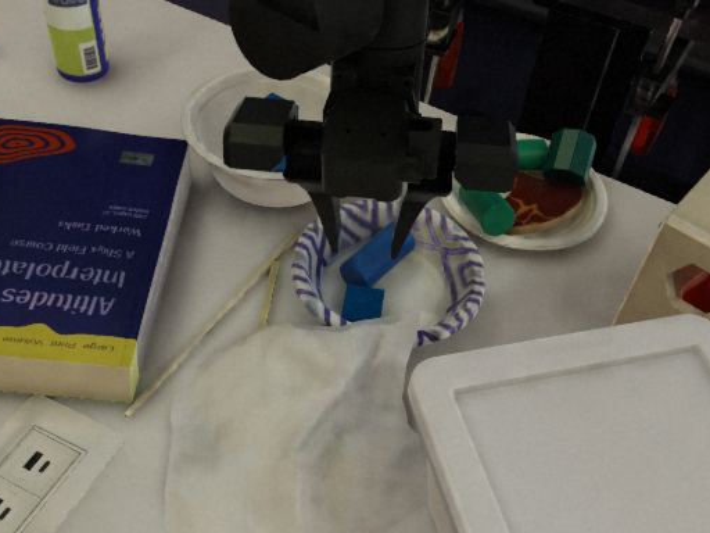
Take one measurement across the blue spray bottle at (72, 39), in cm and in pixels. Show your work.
Actual size ≈ 4.9 cm
Edge pixels: (51, 43), (105, 34)
Size in the image = √((105 - 51)² + (43 - 34)²) = 55 px
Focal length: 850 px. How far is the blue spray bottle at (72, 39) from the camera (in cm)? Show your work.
Depth = focal length · actual size / size in the image = 850 · 4.9 / 55 = 75.7 cm
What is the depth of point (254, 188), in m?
0.69
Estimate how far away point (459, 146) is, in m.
0.53
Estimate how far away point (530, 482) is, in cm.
44.2
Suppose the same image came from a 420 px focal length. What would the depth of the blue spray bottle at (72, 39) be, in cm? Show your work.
Depth = focal length · actual size / size in the image = 420 · 4.9 / 55 = 37.4 cm
